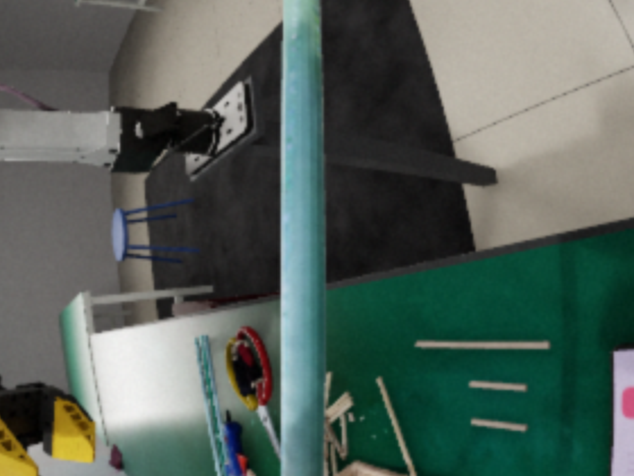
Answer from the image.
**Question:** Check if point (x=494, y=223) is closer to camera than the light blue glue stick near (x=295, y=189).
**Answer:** no

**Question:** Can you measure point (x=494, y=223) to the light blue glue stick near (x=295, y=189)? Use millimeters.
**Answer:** 1100 millimeters

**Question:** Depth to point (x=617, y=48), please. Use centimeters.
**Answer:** 77 centimeters

